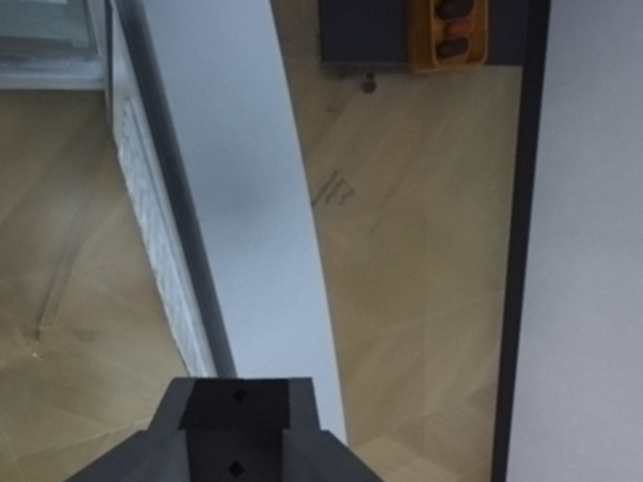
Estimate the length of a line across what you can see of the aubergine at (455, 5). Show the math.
Real size ≈ 10.2 cm
Edges: (435, 9), (475, 3)
Size in pixels = √((475 - 435)² + (9 - 3)²) = 40 px
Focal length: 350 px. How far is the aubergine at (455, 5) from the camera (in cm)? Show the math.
Distance from the camera = focal length × real size / size in pixels = 350 × 10.2 / 40 = 89.2 cm
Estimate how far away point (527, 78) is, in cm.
114.9
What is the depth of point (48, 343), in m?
0.745
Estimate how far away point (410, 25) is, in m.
0.914
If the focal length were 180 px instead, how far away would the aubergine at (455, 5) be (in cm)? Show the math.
Distance from the camera = focal length × real size / size in pixels = 180 × 10.2 / 40 = 45.9 cm
